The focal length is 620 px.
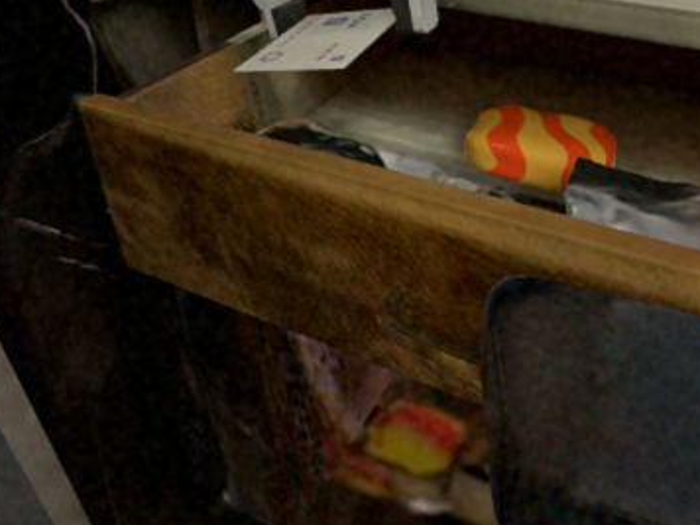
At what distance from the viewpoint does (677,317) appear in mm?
196

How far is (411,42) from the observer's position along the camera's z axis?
0.670m

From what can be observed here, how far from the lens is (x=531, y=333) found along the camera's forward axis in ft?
0.634

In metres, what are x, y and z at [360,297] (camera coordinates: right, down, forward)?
(0.006, 0.017, 0.328)

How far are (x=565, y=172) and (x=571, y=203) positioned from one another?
0.309ft

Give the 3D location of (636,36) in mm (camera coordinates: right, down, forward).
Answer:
(148, -117, 304)

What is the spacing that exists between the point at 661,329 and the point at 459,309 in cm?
11.5

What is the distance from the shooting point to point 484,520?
87.9 cm

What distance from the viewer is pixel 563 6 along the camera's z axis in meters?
0.313

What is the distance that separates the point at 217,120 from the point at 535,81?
324mm

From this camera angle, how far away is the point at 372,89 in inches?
22.97

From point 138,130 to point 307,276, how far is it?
4.75 inches

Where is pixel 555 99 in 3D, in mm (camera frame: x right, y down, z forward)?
(192, -152, 557)

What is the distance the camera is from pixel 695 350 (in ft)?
0.608

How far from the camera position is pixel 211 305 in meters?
0.635

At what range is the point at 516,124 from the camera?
0.451 m
